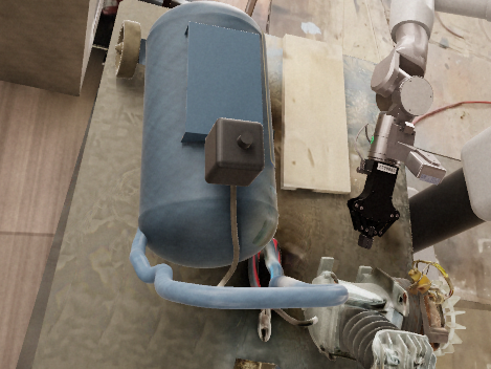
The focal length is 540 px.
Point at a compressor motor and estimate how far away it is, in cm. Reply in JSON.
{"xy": [410, 330], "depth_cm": 95.6}
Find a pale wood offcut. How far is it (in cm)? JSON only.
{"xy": [319, 65], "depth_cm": 131.2}
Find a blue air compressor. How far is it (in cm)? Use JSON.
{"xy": [225, 108], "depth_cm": 82.6}
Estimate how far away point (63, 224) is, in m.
1.601
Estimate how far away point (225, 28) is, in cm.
89.5
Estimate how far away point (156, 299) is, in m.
0.950
